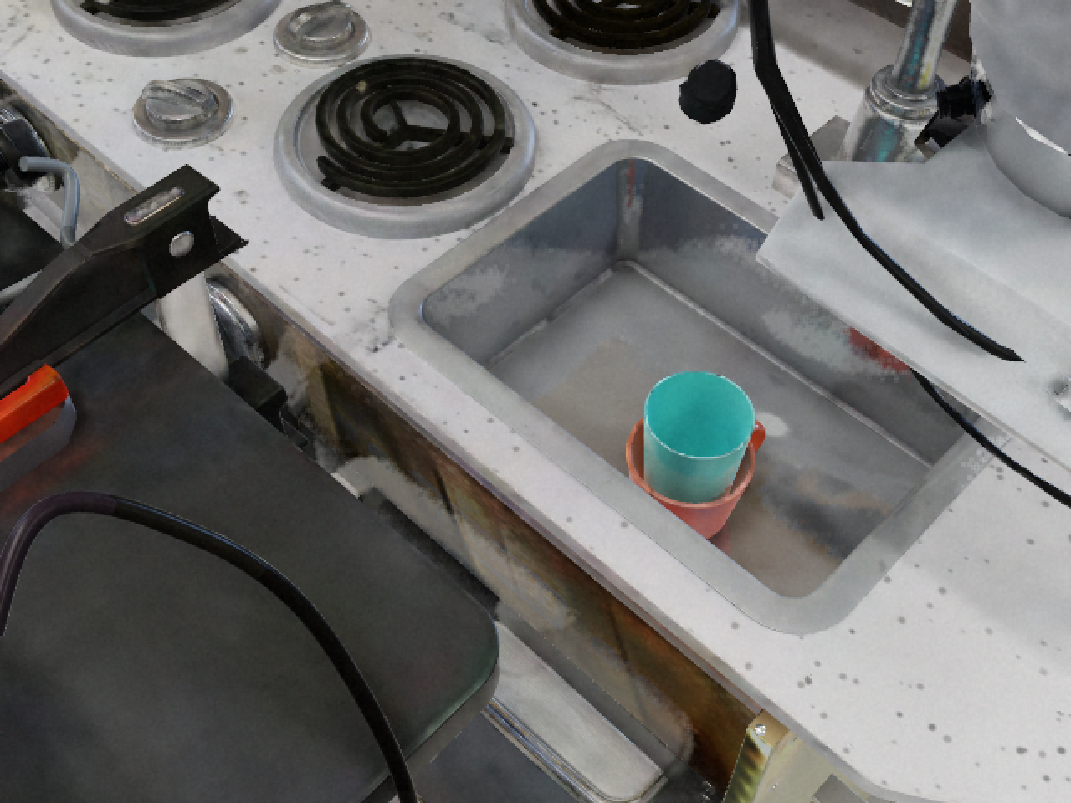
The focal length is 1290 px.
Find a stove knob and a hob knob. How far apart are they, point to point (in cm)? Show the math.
Stove knob: pixel (168, 104), depth ~ 66.8 cm
Hob knob: pixel (312, 29), depth ~ 70.8 cm
Offset in the image plane ~ 8.5 cm
Depth offset = 70.8 - 66.8 = 4.0 cm
Distance = sqrt(offset in the image plane**2 + depth offset**2) = sqrt(8.5**2 + 4.0**2) = 9.4 cm
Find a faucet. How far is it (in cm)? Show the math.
Pixel: (924, 67)
Opposite edges: (902, 37), (943, 50)
Size in pixels = sqrt((943 - 902)**2 + (50 - 37)**2) = 43 px
Real size ~ 1.9 cm
Distance = focal length * real size / size in pixels = 1290 * 1.9 / 43 = 57.0 cm
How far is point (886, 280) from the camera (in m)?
0.38
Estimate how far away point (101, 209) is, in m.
0.72
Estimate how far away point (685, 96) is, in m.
0.36
